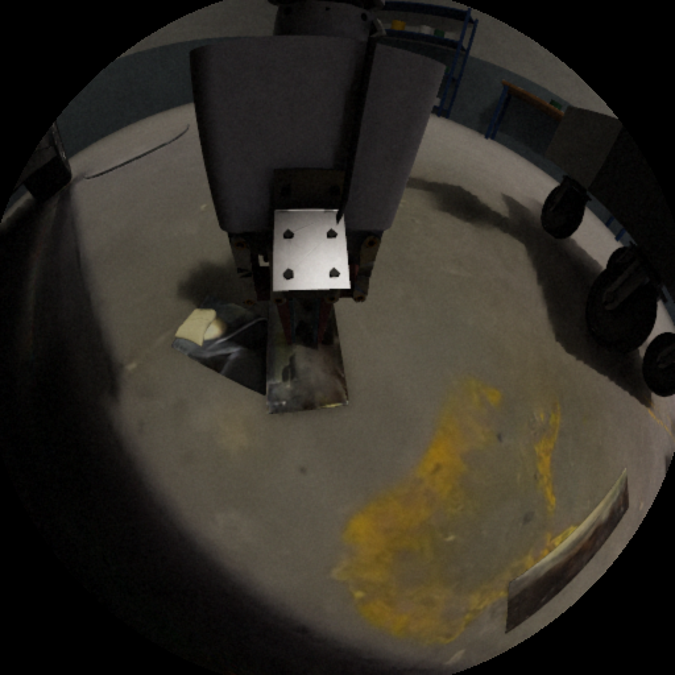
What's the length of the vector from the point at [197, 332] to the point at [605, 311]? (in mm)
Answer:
621 millimetres
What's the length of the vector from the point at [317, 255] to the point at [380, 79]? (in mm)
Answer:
68 millimetres
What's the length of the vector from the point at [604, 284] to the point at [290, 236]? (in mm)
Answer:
556 millimetres
